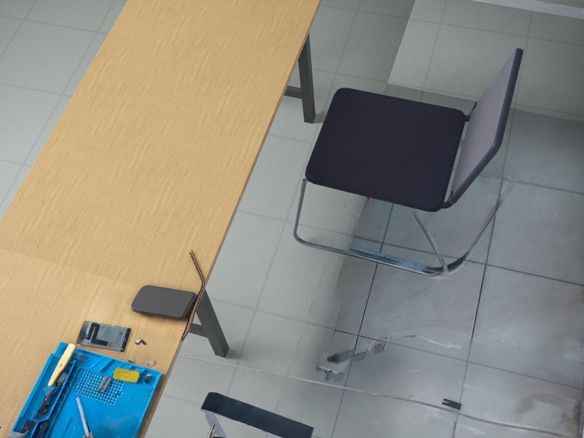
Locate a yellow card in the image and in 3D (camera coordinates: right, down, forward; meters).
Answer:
[123, 372], at (-0.436, 0.398, 1.960)

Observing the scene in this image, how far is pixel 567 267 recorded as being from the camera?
2.839 metres

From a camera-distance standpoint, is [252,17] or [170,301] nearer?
[170,301]

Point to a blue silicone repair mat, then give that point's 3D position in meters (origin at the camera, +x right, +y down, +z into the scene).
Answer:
(110, 405), at (-0.460, 0.474, 1.924)

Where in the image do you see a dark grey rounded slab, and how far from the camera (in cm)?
(166, 302), 204.5 cm

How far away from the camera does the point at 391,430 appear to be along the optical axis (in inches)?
101.59

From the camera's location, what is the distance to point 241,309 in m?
2.850

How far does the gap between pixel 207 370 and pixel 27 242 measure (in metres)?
0.857

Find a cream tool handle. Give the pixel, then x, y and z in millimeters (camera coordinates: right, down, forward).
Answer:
[62, 364], at (-597, 379, 1975)

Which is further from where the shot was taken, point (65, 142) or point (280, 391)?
point (280, 391)

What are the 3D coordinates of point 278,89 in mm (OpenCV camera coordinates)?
(-42, -413, 2416)

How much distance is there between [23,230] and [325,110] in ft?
4.967

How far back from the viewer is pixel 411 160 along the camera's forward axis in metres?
2.625

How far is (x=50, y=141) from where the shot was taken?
237.8 centimetres

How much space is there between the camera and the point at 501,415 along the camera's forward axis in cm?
257.9

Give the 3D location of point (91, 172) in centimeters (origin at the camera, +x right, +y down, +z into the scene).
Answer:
(-60.9, -14.0, 230.3)

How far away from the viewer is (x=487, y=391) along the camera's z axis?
8.605ft

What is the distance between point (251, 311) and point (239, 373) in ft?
0.800

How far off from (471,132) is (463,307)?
2.174 ft

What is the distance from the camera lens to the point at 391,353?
2720 millimetres

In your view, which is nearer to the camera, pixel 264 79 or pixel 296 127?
pixel 264 79
